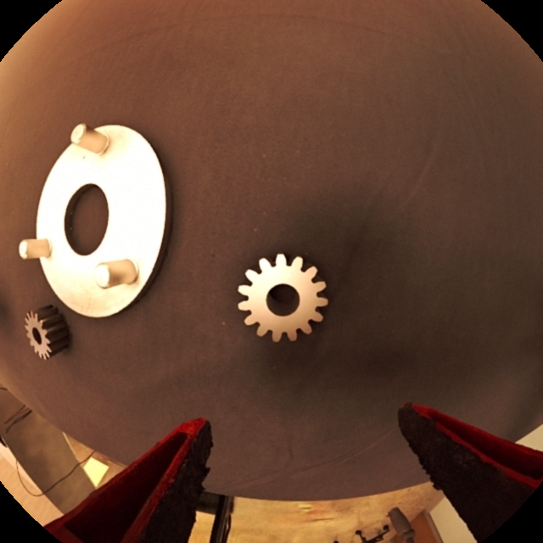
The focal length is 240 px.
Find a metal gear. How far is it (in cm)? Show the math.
Location: (299, 316)
Endpoints: (250, 267), (308, 321)
Span in the image = √((308 − 250)² + (321 − 267)²) = 79 px
Real span ≈ 3.8 cm
Distance = focal length × real span / span in the image = 240 × 3.8 / 79 = 11.5 cm
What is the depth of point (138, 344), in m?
0.141
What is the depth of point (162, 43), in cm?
11.3
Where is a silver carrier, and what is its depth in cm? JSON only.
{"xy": [146, 206], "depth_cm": 12.2}
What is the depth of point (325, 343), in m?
0.136
